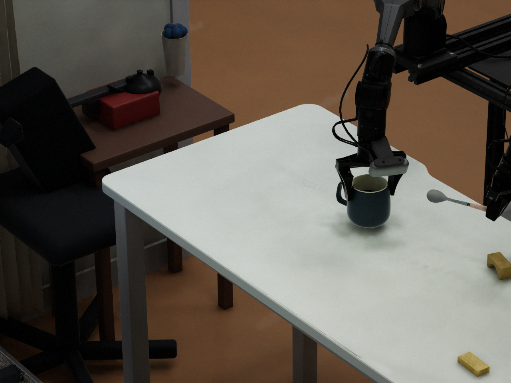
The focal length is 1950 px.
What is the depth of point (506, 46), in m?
4.438
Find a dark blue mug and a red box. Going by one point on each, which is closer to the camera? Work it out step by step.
Dark blue mug: at (372, 214), depth ≈ 395.9 cm
Red box: at (109, 110), depth ≈ 475.2 cm
Comparison: 395.9 < 475.2
Closer to the camera: dark blue mug
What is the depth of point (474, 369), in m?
3.539
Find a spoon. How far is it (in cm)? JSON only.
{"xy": [438, 196], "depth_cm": 388.4}
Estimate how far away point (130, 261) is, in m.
4.266
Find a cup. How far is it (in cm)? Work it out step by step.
Pixel: (171, 48)
Edge pixels: (163, 53), (186, 54)
Apparent size = √((186 - 163)² + (54 - 53)²) = 23 px
Real size ≈ 5.7 cm
Distance = focal length × real size / apparent size = 1950 × 5.7 / 23 = 483.3 cm
